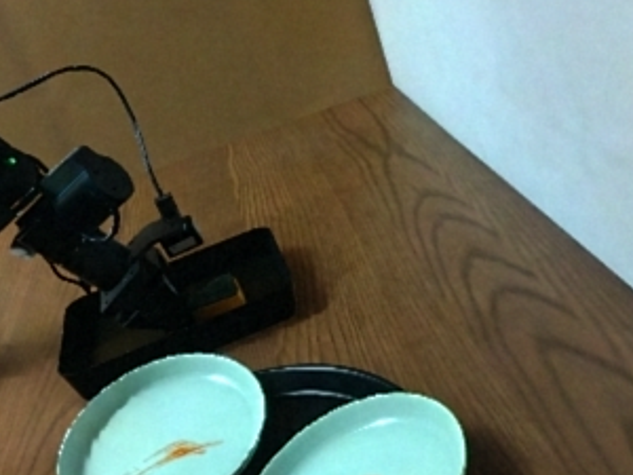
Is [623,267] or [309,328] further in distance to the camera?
[309,328]

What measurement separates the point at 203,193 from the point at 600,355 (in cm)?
81.6

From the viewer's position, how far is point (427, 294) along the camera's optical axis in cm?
82.3

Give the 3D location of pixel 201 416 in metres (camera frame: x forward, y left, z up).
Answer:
(0.729, 0.105, -0.168)

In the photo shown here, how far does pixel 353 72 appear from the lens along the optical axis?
1.50m

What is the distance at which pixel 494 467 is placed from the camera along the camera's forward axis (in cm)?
57.7

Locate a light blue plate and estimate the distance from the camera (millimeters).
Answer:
[125, 435], 733 millimeters

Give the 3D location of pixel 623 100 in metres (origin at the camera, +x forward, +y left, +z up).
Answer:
(0.602, -0.249, 0.111)

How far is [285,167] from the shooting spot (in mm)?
1300

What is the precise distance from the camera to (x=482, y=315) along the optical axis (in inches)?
29.75

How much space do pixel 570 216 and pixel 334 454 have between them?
14.79 inches

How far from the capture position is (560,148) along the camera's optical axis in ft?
2.54

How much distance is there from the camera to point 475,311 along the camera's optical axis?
0.77 m

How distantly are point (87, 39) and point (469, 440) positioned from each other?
3.522ft

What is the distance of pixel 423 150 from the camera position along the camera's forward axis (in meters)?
1.18

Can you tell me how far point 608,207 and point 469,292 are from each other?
0.566 ft
